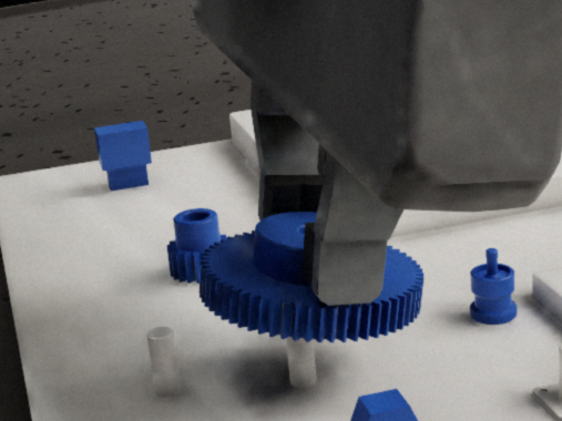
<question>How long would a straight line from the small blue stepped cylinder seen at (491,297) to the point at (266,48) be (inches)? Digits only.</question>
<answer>4.4</answer>
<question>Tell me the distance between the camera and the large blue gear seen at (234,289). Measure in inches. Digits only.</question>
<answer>12.9</answer>
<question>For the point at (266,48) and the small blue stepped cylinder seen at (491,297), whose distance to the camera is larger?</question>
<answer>small blue stepped cylinder seen at (491,297)</answer>
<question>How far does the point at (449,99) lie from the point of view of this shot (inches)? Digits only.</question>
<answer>9.2</answer>
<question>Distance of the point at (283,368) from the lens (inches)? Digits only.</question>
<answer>14.5</answer>
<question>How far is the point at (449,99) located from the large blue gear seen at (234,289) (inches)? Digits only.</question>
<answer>4.4</answer>
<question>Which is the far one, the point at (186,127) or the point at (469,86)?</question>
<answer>point at (186,127)</answer>
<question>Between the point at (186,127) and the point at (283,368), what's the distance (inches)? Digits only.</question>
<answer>11.2</answer>
